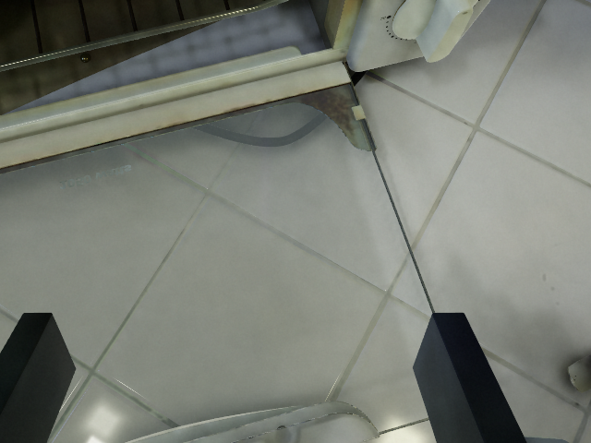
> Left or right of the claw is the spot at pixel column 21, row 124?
Left.
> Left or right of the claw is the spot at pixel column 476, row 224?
Right.
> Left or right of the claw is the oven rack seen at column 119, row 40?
Left.
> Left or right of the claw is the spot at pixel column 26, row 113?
Left.
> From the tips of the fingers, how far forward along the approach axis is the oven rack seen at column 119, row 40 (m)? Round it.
0.11 meters.
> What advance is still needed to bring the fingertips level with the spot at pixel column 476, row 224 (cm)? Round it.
11 centimeters.
